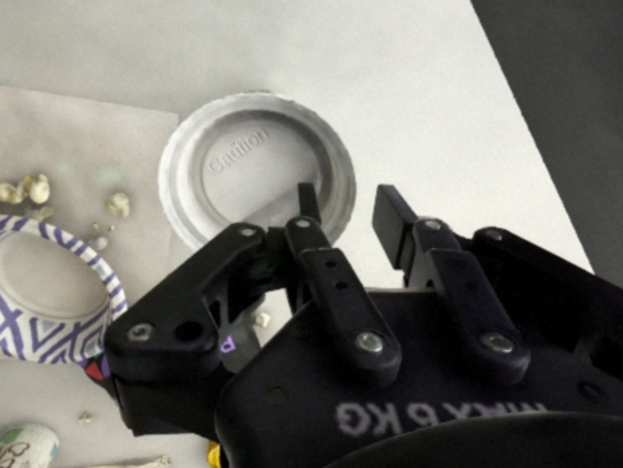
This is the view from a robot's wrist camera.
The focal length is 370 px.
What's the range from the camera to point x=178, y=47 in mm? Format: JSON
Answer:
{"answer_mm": 244}
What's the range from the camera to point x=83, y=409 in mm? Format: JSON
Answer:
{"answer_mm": 421}
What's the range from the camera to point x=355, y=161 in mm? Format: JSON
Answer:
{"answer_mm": 298}
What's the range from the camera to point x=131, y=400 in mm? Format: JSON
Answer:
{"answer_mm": 79}
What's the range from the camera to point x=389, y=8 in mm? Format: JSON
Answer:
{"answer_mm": 245}
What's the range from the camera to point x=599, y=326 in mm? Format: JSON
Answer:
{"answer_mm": 93}
